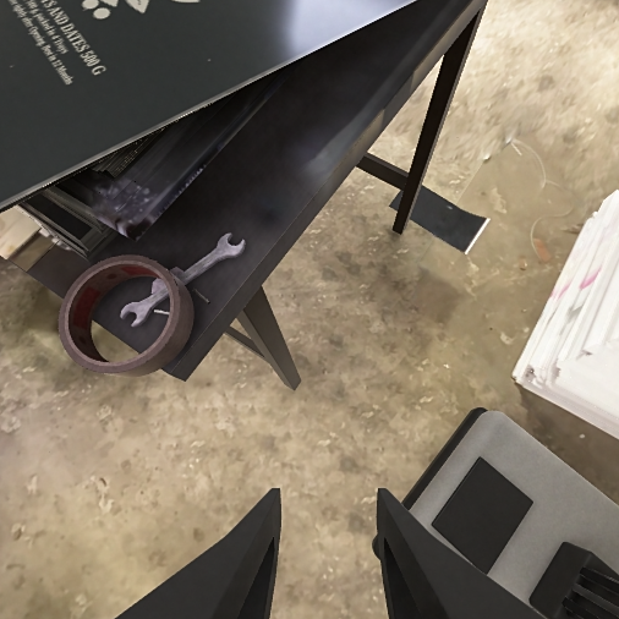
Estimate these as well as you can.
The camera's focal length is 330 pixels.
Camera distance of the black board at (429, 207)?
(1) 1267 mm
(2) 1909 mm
1
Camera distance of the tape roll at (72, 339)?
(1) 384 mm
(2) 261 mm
2
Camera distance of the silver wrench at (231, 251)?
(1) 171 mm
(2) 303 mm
2
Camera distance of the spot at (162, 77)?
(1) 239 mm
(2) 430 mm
1
